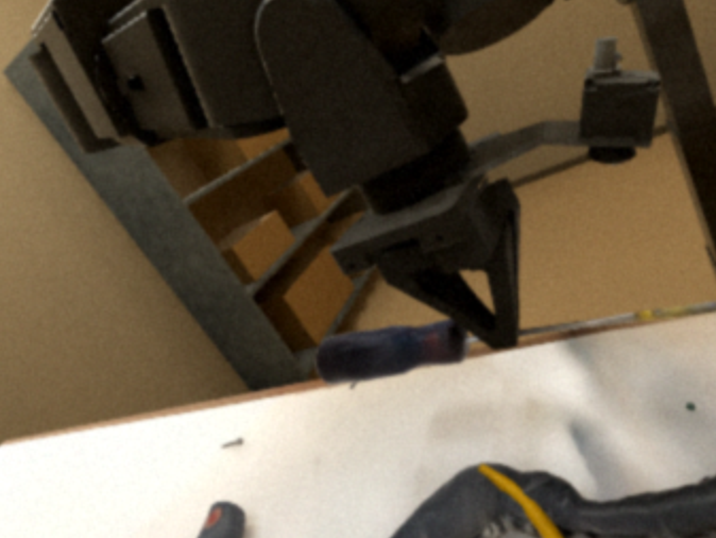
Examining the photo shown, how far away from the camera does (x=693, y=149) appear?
48.7cm

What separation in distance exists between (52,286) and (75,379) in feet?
1.111

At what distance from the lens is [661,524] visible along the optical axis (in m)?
0.180

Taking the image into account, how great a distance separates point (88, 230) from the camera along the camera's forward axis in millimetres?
1832

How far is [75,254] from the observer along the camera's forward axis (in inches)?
70.01

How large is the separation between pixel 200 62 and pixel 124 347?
186.9cm

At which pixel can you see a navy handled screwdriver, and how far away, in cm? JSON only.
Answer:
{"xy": [364, 362], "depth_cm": 28.3}

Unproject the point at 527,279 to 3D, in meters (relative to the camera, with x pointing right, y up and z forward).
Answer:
(0.753, -0.030, 1.888)

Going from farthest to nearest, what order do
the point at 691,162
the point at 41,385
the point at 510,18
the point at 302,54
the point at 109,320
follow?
the point at 109,320 > the point at 41,385 > the point at 691,162 > the point at 510,18 > the point at 302,54

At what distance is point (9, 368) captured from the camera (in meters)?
1.555

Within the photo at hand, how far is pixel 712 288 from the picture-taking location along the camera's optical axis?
1306 mm

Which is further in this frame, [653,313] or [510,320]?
[510,320]

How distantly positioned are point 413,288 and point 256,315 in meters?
1.752

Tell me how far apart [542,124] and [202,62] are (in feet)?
0.507

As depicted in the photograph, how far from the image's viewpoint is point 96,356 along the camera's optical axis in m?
1.762

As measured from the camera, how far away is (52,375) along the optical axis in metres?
1.642

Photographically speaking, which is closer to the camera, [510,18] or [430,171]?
[430,171]

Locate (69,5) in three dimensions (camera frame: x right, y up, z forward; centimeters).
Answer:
(-17.8, 16.7, 27.9)
